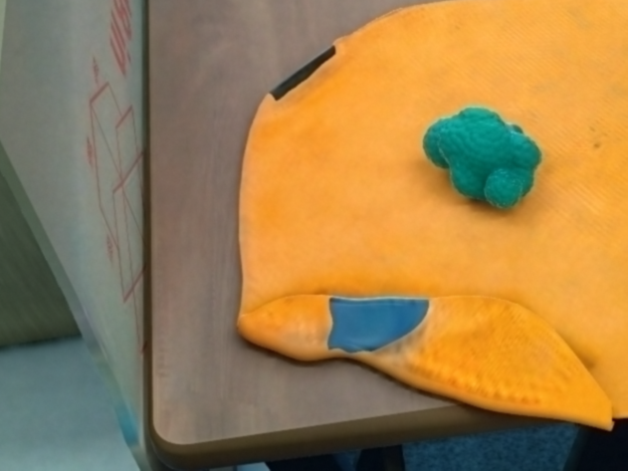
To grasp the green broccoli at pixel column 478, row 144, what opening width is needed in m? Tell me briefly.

Around 0.048m, I'd say.

